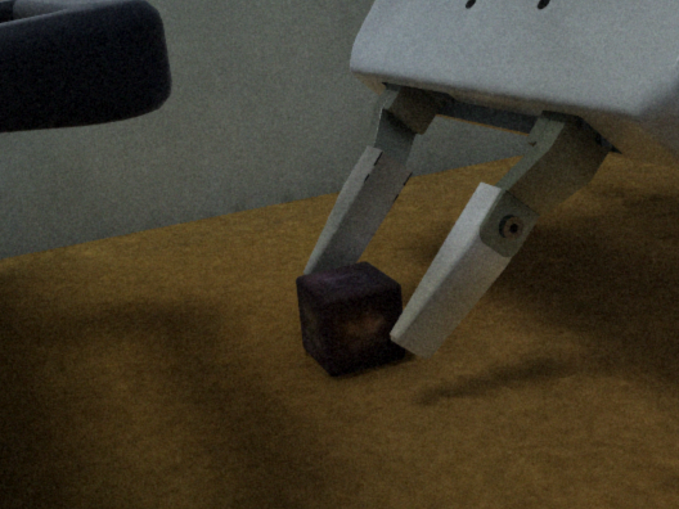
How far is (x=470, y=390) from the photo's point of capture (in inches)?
12.16

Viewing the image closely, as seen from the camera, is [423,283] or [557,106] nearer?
[557,106]

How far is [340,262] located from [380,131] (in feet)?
0.191

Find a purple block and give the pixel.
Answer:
[346, 341]

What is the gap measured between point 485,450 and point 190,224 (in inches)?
12.02

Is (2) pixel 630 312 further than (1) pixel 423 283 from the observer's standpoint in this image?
Yes

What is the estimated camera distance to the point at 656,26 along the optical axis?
24.8 cm

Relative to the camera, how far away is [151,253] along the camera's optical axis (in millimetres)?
486

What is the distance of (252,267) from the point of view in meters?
0.449

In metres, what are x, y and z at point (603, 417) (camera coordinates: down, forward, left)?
(0.053, 0.284, -0.086)

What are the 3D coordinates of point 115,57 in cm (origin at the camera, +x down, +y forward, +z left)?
(-4.1, 18.2, 4.7)

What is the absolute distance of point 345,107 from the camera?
0.560 m

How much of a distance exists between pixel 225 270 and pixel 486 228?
0.198 metres

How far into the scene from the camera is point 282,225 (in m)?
0.514

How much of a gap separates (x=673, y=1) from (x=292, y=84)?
321 mm

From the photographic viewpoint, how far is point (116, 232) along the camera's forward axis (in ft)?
1.716

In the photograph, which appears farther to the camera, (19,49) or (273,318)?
(273,318)

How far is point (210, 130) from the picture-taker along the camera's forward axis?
20.82 inches
